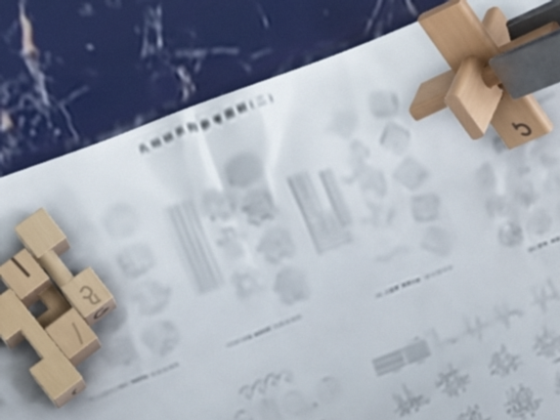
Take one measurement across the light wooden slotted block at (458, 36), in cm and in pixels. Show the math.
Actual size ≈ 2.9 cm
Opposite edges: (438, 51), (480, 21)
Size in the image = sqrt((480 - 438)^2 + (51 - 21)^2) = 52 px
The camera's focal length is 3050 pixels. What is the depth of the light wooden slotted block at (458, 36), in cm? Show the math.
Depth = focal length * actual size / size in the image = 3050 * 2.9 / 52 = 170.1 cm
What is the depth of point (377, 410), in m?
1.637
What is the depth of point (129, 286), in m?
1.654
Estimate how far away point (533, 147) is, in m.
1.675
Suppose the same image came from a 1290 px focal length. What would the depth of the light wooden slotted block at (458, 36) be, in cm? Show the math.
Depth = focal length * actual size / size in the image = 1290 * 2.9 / 52 = 71.9 cm
